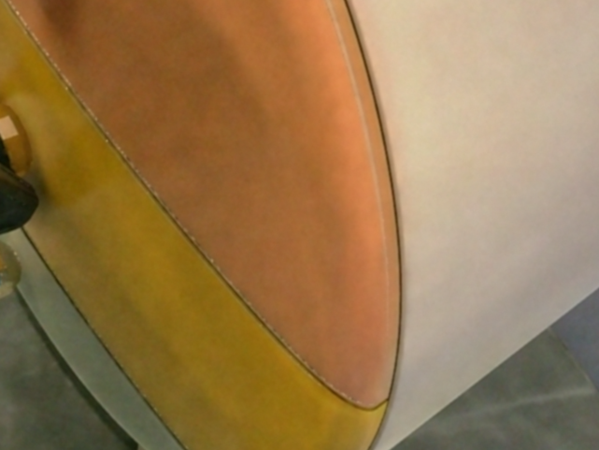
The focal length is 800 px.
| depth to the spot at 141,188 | 0.169 m. |
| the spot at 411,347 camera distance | 0.152 m. |
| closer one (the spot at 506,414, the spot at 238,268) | The spot at 238,268. |
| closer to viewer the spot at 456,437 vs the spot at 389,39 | The spot at 389,39. |
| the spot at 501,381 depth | 0.390 m. |
